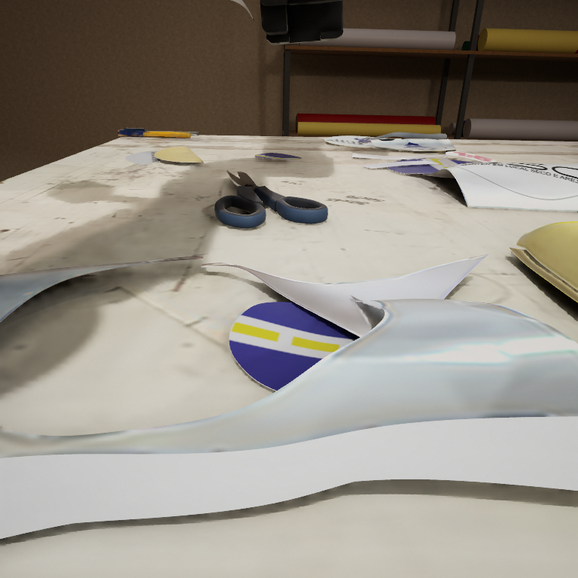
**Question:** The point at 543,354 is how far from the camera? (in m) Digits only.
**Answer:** 0.093

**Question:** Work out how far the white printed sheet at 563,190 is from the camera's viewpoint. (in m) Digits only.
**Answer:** 0.321

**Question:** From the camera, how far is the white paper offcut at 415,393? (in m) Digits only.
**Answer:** 0.083

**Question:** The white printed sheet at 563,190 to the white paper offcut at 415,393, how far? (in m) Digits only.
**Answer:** 0.307

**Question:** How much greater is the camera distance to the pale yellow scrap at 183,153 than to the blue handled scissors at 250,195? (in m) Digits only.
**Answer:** 0.205

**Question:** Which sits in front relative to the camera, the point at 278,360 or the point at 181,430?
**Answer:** point at 181,430

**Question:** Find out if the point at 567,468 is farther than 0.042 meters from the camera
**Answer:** Yes.

